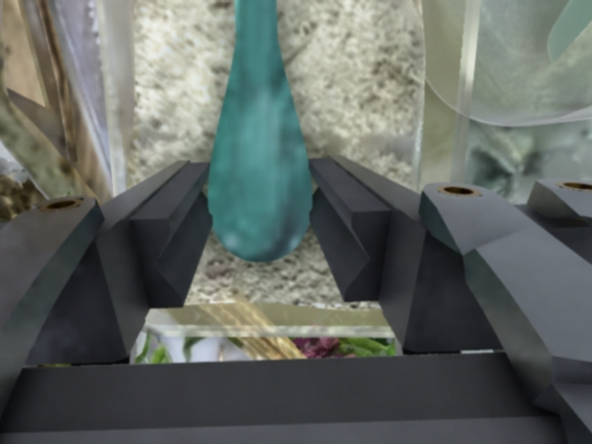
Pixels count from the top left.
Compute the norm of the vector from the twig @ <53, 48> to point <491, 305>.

Roughly 20.0 cm in a straight line.

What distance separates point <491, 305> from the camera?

2.8 cm, roughly.

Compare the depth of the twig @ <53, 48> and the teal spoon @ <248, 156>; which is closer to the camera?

Closer: the teal spoon

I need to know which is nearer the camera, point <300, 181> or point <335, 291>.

point <300, 181>

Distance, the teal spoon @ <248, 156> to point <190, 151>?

Close to 2.4 cm.

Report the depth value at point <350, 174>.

Depth: 8.3 cm.

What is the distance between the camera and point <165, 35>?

Estimated at 10.6 cm.

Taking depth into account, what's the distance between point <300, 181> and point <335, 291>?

Approximately 5.2 cm.

